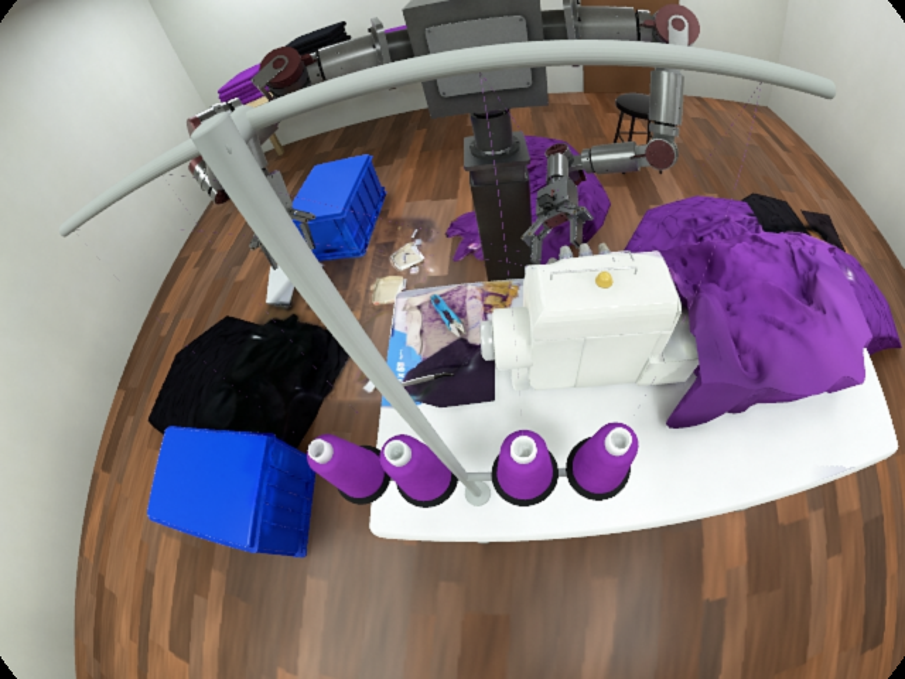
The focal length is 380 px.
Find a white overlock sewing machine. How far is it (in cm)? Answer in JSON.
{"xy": [566, 335], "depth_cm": 52.3}
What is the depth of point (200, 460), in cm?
117.7
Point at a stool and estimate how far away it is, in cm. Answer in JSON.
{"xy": [639, 101], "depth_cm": 174.9}
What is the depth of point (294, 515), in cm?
126.3
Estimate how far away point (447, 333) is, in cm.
78.3
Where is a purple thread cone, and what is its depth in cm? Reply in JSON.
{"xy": [532, 468], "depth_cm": 35.2}
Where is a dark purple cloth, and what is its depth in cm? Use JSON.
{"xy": [477, 385], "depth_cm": 70.5}
